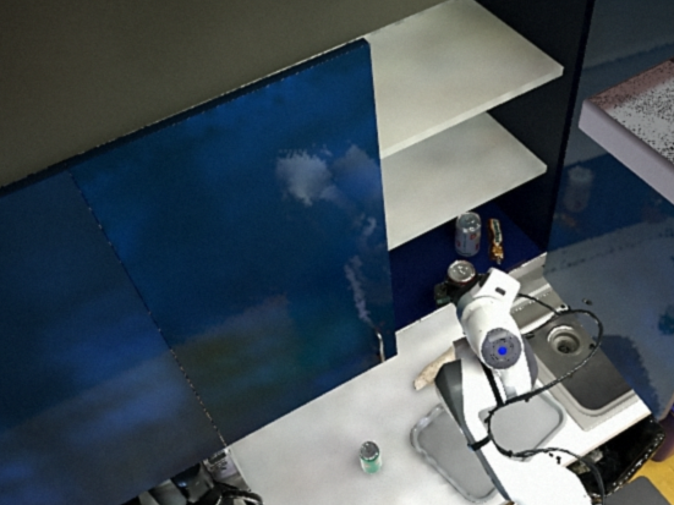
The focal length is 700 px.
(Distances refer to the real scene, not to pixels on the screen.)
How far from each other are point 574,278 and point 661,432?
1.12 meters

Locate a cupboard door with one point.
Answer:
(212,230)

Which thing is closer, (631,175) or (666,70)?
(666,70)

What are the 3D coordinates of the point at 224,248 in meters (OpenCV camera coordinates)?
(-0.176, -0.006, 1.104)

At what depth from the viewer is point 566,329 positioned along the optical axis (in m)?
2.41

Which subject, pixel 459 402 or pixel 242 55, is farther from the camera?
pixel 459 402

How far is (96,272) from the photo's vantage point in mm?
1008

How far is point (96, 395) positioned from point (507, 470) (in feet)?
2.34

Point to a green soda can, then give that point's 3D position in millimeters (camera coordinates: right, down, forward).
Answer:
(373, 464), at (104, 598, 1969)

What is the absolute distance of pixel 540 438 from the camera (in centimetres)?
202.9

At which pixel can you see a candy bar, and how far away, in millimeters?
[494, 226], 1691 millimeters

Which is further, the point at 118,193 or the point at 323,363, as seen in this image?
the point at 323,363

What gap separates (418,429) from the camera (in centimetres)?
208.3

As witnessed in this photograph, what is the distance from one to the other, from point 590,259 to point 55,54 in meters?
1.10

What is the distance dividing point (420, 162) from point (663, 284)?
0.56m

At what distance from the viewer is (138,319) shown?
111.6cm

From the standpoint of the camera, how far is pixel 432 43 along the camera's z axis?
138.1 cm

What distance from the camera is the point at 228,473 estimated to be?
184.7cm

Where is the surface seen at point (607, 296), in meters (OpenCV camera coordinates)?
(0.563, 0.092, 1.449)

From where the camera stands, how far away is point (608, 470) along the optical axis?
2551mm
